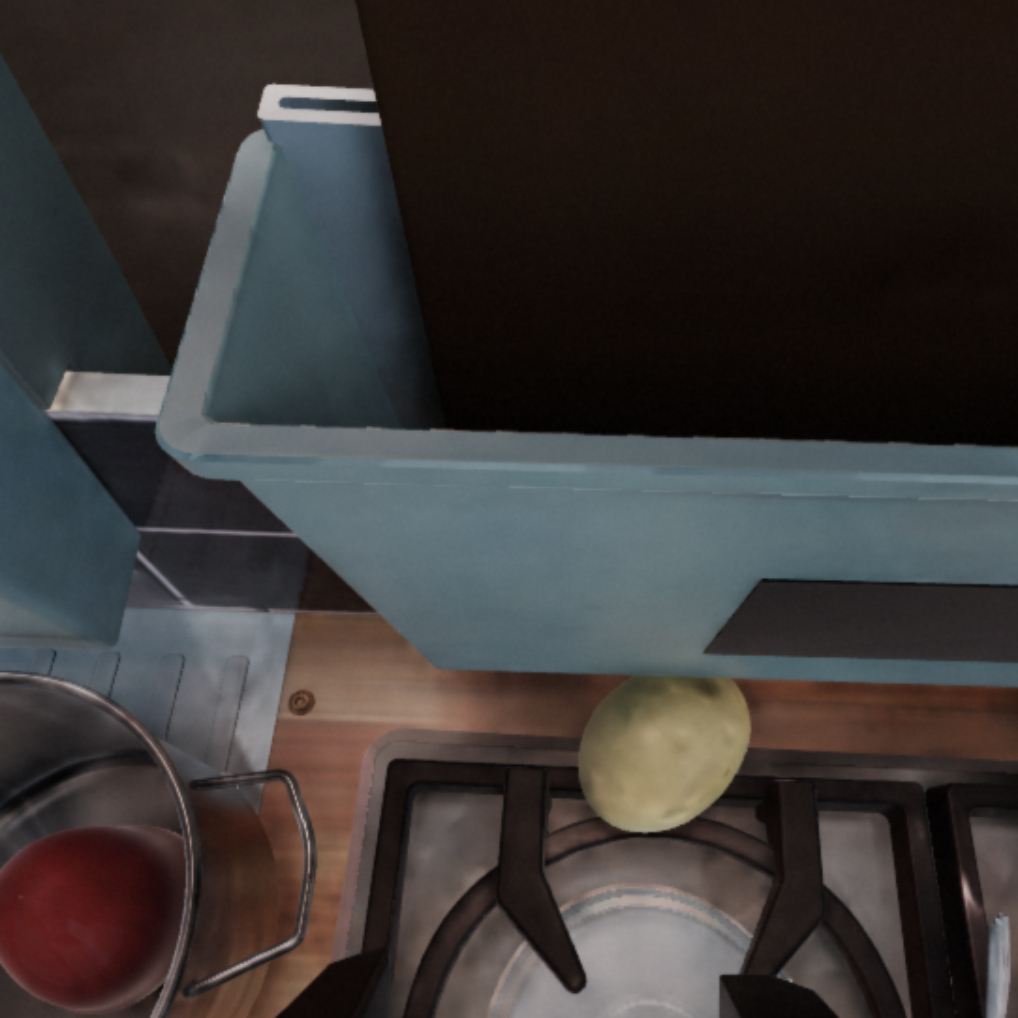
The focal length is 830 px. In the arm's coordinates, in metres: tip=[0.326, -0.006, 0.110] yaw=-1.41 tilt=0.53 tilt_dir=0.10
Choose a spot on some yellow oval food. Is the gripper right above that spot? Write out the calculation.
Yellow oval food: at (648, 784)
Going straight down, the gripper lands at: (559, 991)
Error right in the picture ≈ 0.018 m
Error up in the picture ≈ 0.041 m
Picture right, in the arm's axes = (cos(yaw), sin(yaw)) = (cos(-1.41), sin(-1.41)) = (0.160, -0.987)
Picture up, in the arm's axes = (-sin(yaw), cos(yaw)) = (0.987, 0.160)
Move = error right * picture right + error up * picture up = 0.018 * (0.160, -0.987) + 0.041 * (0.987, 0.160) = (0.043, -0.011) m
Goal = tip + move = (0.326, -0.006) + (0.043, -0.011) = (0.369, -0.017) m
Length of the move = sqrt(0.043^2 + (-0.011)^2) = 0.044 m
Lined up (within 0.02 m)? 0.044 >= 0.02, so no
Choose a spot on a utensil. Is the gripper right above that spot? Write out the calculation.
Utensil: at (998, 930)
Going straight down, the gripper lands at: (559, 991)
Error right in the picture ≈ 0.088 m
Error up in the picture ≈ 0.012 m
Picture right, in the arm's axes = (cos(yaw), sin(yaw)) = (cos(-1.41), sin(-1.41)) = (0.160, -0.987)
Picture up, in the arm's axes = (-sin(yaw), cos(yaw)) = (0.987, 0.160)
Move = error right * picture right + error up * picture up = 0.088 * (0.160, -0.987) + 0.012 * (0.987, 0.160) = (0.026, -0.085) m
Goal = tip + move = (0.326, -0.006) + (0.026, -0.085) = (0.352, -0.091) m
Length of the move = sqrt(0.026^2 + (-0.085)^2) = 0.089 m
Lined up (within 0.02 m)? 0.089 >= 0.02, so no
